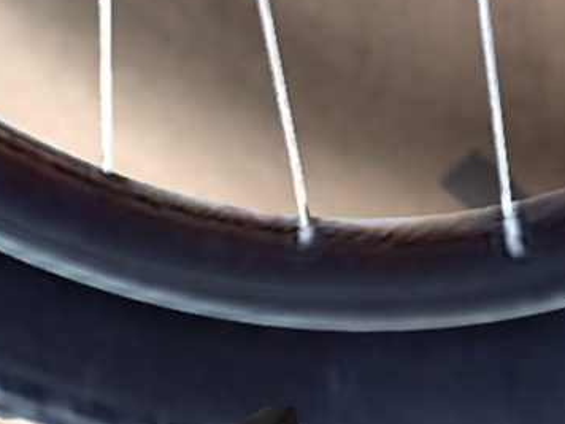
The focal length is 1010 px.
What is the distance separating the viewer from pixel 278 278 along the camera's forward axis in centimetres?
23.0

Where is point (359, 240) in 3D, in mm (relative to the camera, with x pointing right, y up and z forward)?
(17, -6, 229)

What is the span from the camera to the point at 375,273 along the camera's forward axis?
22.4 centimetres

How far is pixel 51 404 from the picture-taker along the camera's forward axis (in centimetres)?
24.7

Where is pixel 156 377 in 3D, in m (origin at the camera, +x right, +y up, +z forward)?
(-0.028, -0.038, 0.239)

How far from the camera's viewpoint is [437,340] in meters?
0.226

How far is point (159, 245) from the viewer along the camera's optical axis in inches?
9.33

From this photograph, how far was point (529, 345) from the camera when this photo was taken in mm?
217

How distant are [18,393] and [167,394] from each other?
35 millimetres

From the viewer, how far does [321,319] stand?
23.1 centimetres

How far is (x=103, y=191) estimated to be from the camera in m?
0.243

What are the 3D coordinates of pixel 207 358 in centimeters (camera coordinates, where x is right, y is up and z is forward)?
(-1.7, -3.4, 23.8)

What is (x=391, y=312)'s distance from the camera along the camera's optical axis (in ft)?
0.740
